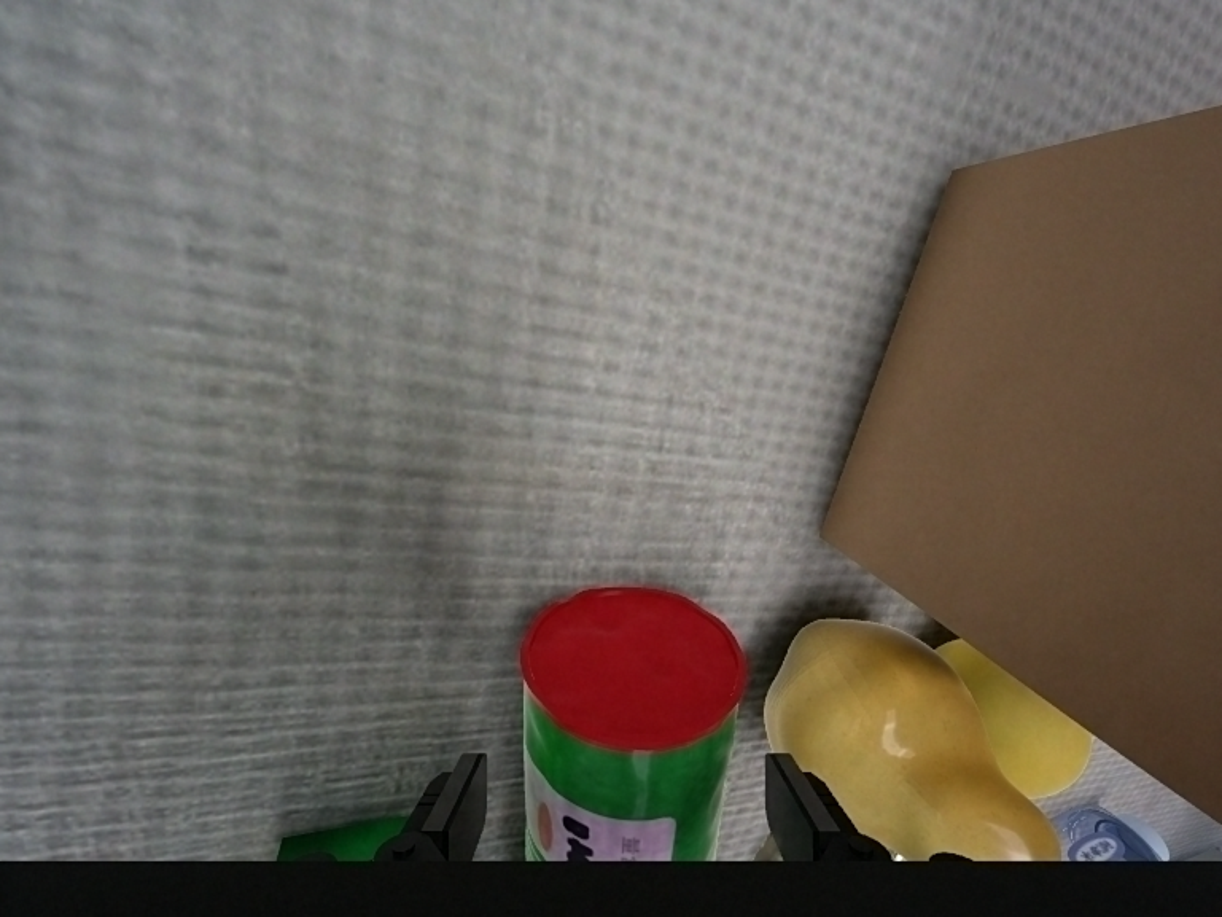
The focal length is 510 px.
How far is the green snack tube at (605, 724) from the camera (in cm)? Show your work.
Real span: about 5.8 cm
Edge pixels: (523, 724), (734, 724)
Span in pixels = 734 - 523 = 211 px
Depth = focal length * real span / span in pixels = 510 * 5.8 / 211 = 14.0 cm
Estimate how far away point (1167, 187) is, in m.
0.12
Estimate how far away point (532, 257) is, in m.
0.14
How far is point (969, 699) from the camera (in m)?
0.18
